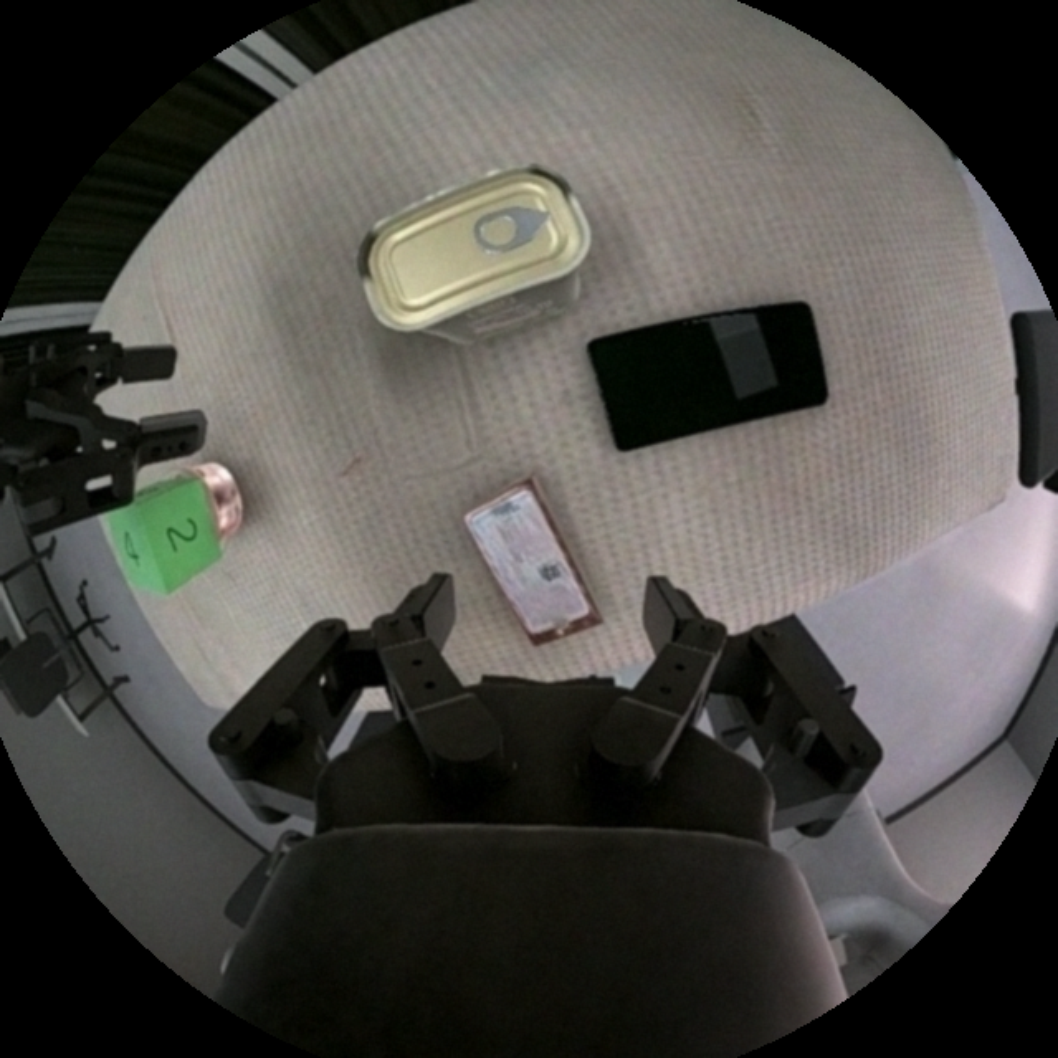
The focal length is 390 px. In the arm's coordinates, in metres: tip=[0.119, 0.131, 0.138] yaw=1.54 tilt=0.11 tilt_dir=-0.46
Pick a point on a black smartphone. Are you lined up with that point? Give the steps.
Black smartphone: at (655, 394)
Going straight down, the gripper lands at: (559, 500)
Error right in the image ~ 0.059 m
Error up in the image ~ 0.075 m
Image right, in the arm's axes = (cos(yaw), sin(yaw)) = (cos(1.54), sin(1.54)) = (0.031, 1.000)
Image up, in the arm's axes = (-sin(yaw), cos(yaw)) = (-1.000, 0.031)
Move = error right * image right + error up * image up = 0.059 * (0.031, 1.000) + 0.075 * (-1.000, 0.031) = (-0.073, 0.061) m
Goal = tip + move = (0.119, 0.131) + (-0.073, 0.061) = (0.046, 0.192) m
Length of the move = sqrt((-0.073)**2 + 0.061**2) = 0.095 m
Lined up (within 0.02 m)? 0.095 >= 0.02, so no
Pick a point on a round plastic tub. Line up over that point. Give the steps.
Round plastic tub: at (214, 475)
Going straight down, the gripper lands at: (559, 500)
Error right in the image ~ -0.293 m
Error up in the image ~ 0.029 m
Image right, in the arm's axes = (cos(yaw), sin(yaw)) = (cos(1.54), sin(1.54)) = (0.031, 1.000)
Image up, in the arm's axes = (-sin(yaw), cos(yaw)) = (-1.000, 0.031)
Move = error right * image right + error up * image up = -0.293 * (0.031, 1.000) + 0.029 * (-1.000, 0.031) = (-0.038, -0.292) m
Goal = tip + move = (0.119, 0.131) + (-0.038, -0.292) = (0.081, -0.161) m
Length of the move = sqrt((-0.038)**2 + (-0.292)**2) = 0.294 m
Lined up before the move (within 0.02 m)? 0.294 >= 0.02, so no
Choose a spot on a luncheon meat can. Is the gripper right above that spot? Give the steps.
Luncheon meat can: at (452, 285)
Going straight down, the gripper lands at: (559, 500)
Error right in the image ~ -0.043 m
Error up in the image ~ 0.125 m
Image right, in the arm's axes = (cos(yaw), sin(yaw)) = (cos(1.54), sin(1.54)) = (0.031, 1.000)
Image up, in the arm's axes = (-sin(yaw), cos(yaw)) = (-1.000, 0.031)
Move = error right * image right + error up * image up = -0.043 * (0.031, 1.000) + 0.125 * (-1.000, 0.031) = (-0.126, -0.039) m
Goal = tip + move = (0.119, 0.131) + (-0.126, -0.039) = (-0.007, 0.092) m
Length of the move = sqrt((-0.126)**2 + (-0.039)**2) = 0.132 m
Lined up (within 0.02 m)? 0.132 >= 0.02, so no
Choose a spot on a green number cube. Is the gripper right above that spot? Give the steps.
Green number cube: at (154, 543)
Going straight down, the gripper lands at: (559, 500)
Error right in the image ~ -0.275 m
Error up in the image ~ 0.005 m (measured parallel to the ground, though from here the point appears below the landing spot)
Image right, in the arm's axes = (cos(yaw), sin(yaw)) = (cos(1.54), sin(1.54)) = (0.031, 1.000)
Image up, in the arm's axes = (-sin(yaw), cos(yaw)) = (-1.000, 0.031)
Move = error right * image right + error up * image up = -0.275 * (0.031, 1.000) + 0.005 * (-1.000, 0.031) = (-0.014, -0.275) m
Goal = tip + move = (0.119, 0.131) + (-0.014, -0.275) = (0.105, -0.144) m
Length of the move = sqrt((-0.014)**2 + (-0.275)**2) = 0.275 m
Lined up (within 0.02 m)? 0.275 >= 0.02, so no
